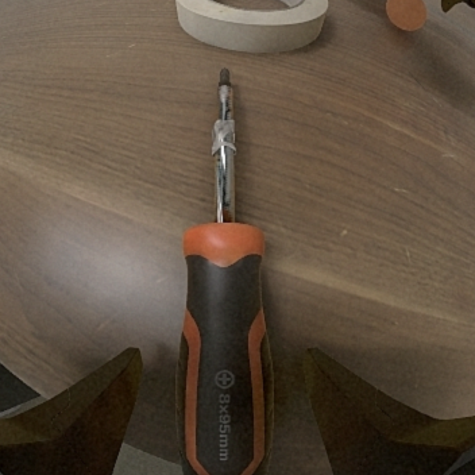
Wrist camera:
The gripper's vertical error to the spot at pixel <278, 108>, expressed in its own frame, is 10.4 centimetres up.
Measured along the approach axis, the fingertips are short of the orange ball by 10.2 centimetres.
Out of the spot at pixel <145, 105> and the masking tape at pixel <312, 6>, the TCP is closer to the spot at pixel <145, 105>.
According to the wrist camera, the orange ball sits relative to the claw's center line at 21.7 centimetres up.
In the gripper's camera frame, the direction toward the spot at pixel <154, 294> is up.
